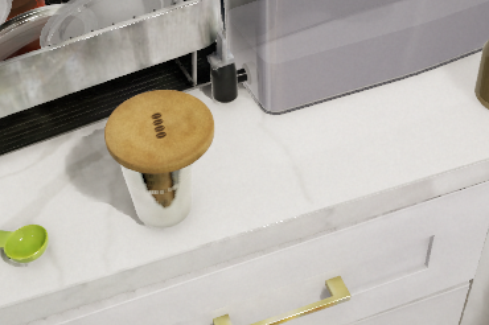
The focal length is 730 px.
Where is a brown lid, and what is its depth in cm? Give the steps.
Location: (181, 123)
Opposite edges: (104, 132), (214, 132)
Size in pixels = 214 - 104 = 110 px
True size ≈ 9.6 cm
Depth = focal length * true size / size in pixels = 730 * 9.6 / 110 = 63.7 cm
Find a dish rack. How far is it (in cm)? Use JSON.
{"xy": [48, 83], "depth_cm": 72.3}
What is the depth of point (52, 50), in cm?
70.4
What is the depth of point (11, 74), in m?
0.700
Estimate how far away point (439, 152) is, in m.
0.732
